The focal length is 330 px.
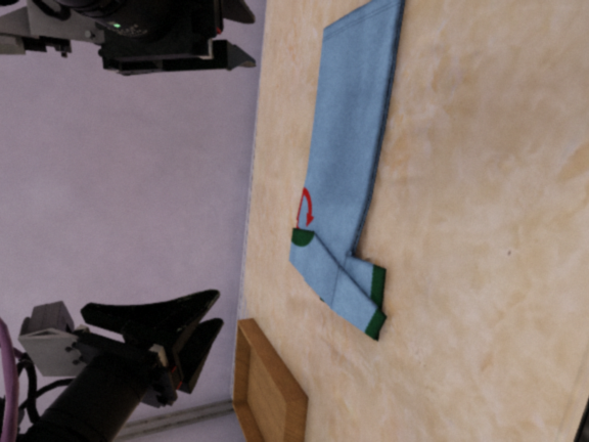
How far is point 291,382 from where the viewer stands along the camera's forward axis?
0.573m

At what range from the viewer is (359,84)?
403 millimetres

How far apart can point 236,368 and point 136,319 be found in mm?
543

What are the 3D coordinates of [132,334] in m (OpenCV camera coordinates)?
(-0.139, 0.097, 0.288)

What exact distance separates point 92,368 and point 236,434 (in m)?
0.769

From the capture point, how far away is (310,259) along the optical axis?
483 millimetres

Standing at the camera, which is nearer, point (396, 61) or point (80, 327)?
point (80, 327)

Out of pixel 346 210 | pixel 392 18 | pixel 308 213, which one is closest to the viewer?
pixel 392 18

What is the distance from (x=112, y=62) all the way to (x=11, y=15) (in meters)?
0.077

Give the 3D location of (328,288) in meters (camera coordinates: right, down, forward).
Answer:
(0.046, 0.087, 0.432)

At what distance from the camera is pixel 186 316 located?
326mm

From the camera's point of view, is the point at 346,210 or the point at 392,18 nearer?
the point at 392,18

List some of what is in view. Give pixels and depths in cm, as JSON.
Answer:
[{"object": "box", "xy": [259, 414], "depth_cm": 74.4}]

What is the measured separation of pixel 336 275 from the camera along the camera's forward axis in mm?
415

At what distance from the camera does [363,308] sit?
0.385m

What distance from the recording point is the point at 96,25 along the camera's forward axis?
0.815 feet

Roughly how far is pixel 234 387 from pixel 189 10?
2.607 ft

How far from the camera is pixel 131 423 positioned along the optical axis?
2.830ft
